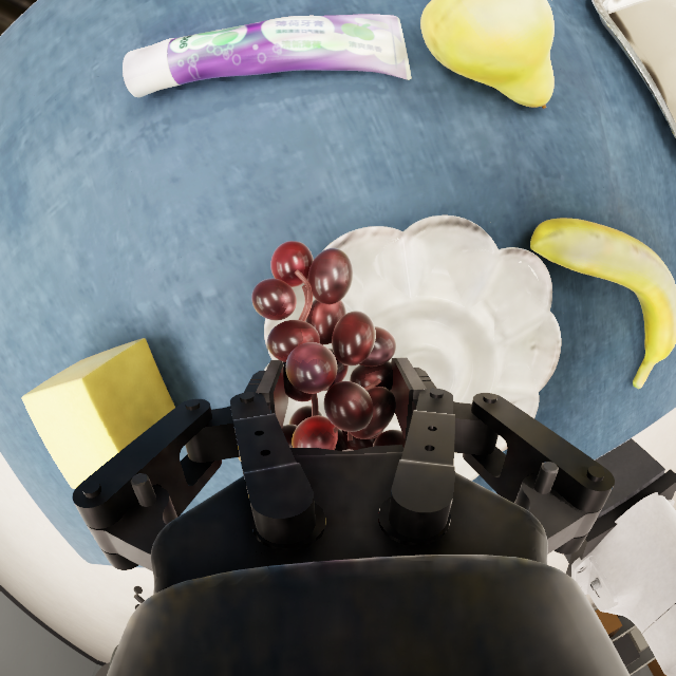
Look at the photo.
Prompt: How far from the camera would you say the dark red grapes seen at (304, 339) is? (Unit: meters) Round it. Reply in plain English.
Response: It's roughly 0.13 metres from the lens.

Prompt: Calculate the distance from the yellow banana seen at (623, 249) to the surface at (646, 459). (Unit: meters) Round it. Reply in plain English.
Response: roughly 0.36 metres

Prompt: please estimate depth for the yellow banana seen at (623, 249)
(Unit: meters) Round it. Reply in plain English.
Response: Somewhere near 0.15 metres.

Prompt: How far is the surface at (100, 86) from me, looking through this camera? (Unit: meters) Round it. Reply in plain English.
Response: The surface at (100, 86) sits about 0.14 metres away.

